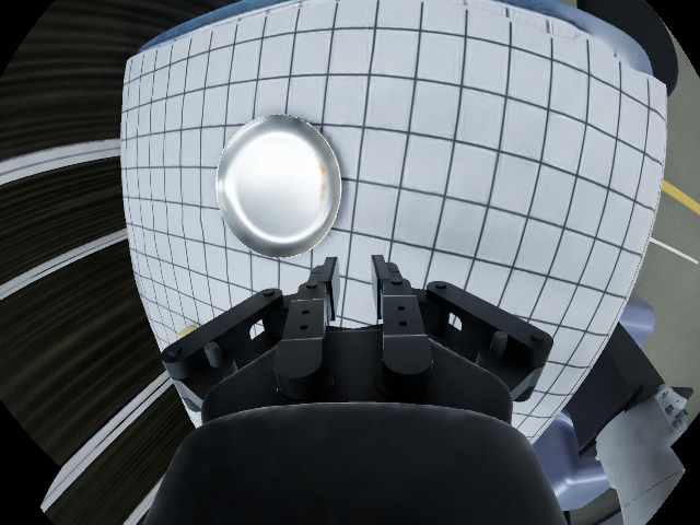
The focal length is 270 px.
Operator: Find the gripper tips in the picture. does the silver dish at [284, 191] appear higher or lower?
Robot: In the picture, the silver dish at [284, 191] appears higher than the gripper tips.
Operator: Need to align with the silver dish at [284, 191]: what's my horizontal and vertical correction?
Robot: Left: 3 inches, up: 1 inch.
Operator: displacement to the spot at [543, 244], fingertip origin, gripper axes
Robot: Right: 7 inches, up: 0 inches, forward: 2 inches.
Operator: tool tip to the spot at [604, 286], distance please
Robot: Around 10 inches.
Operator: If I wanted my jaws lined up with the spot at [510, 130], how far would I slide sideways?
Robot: Right: 5 inches.
